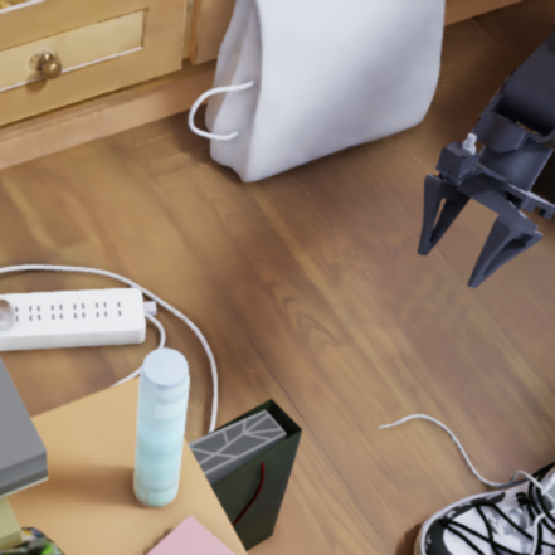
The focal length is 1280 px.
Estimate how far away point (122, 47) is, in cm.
163.9
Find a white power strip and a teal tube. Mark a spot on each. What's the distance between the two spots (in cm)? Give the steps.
White power strip: at (42, 325), depth ≈ 154.6 cm
Teal tube: at (157, 395), depth ≈ 79.8 cm
Gap in the image plane ≈ 14.0 cm
Depth gap = 154.6 − 79.8 = 74.8 cm
Straight-line distance = √(gap in the image plane² + depth gap²) = √(14.0² + 74.8²) = 76.1 cm
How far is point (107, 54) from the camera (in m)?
1.636
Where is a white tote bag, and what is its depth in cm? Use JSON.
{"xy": [351, 57], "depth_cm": 165.4}
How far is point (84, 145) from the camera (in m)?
1.778
